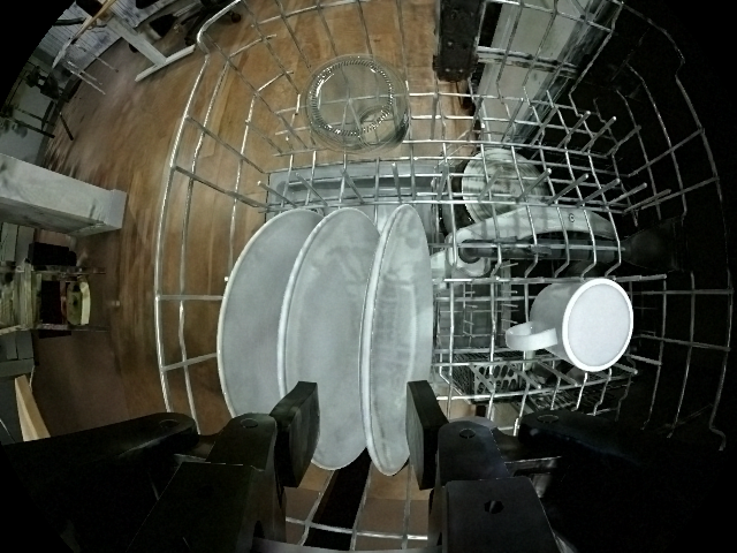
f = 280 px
Q: Roughly how far is the surface at (316,260) from the white plate near (402,244) in the actual scene? Report lengths in millimeters.
A: 74 mm
Q: distance from camera to the surface at (258,527)? Report lengths in millimeters.
A: 27 mm
Q: I need to know: is the dishwasher rack near (648,250) over 100 mm from the camera? Yes or no?
A: yes
Q: the camera and the white plate near (402,244) more than 90 mm apart? Yes or no?
A: yes
